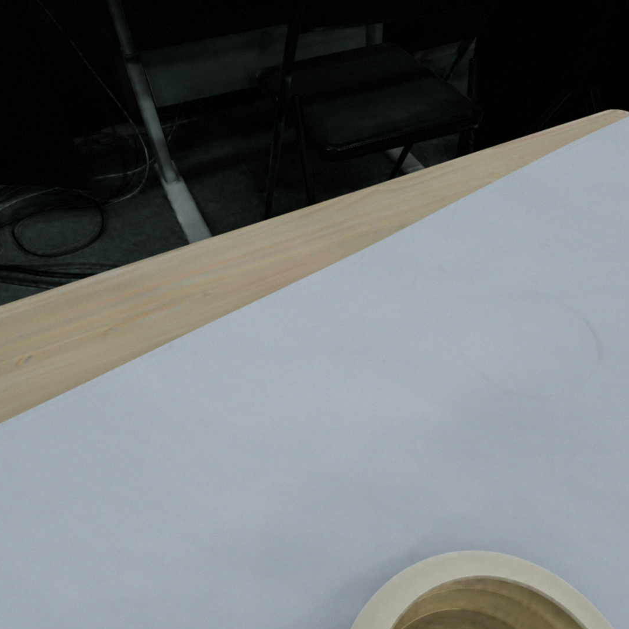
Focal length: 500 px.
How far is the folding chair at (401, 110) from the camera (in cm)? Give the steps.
Physical size: about 44.3 cm
Edges: (276, 110), (483, 110)
Size in pixels = 483 - 276 = 207 px
Distance = focal length * physical size / size in pixels = 500 * 44.3 / 207 = 107.0 cm
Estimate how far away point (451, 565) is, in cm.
17.8
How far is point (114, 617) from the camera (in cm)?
26.2
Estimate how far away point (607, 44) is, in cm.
128.4
